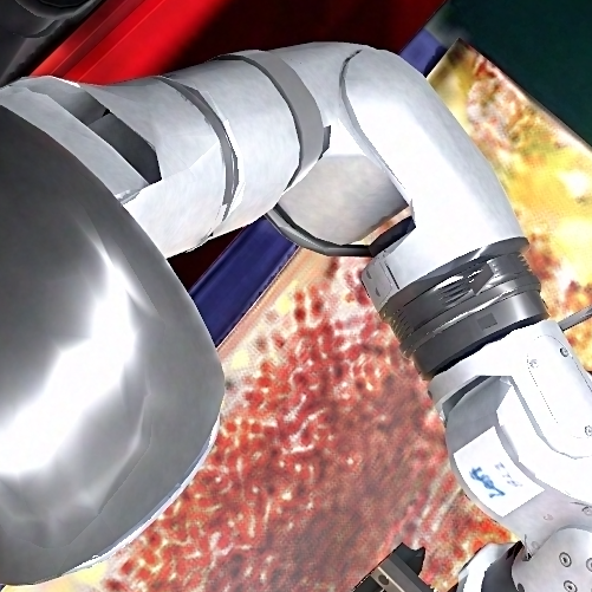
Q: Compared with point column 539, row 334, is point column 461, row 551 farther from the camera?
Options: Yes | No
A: Yes
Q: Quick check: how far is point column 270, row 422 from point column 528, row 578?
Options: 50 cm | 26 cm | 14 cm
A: 26 cm
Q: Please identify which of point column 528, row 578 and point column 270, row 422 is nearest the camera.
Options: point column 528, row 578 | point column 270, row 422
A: point column 528, row 578
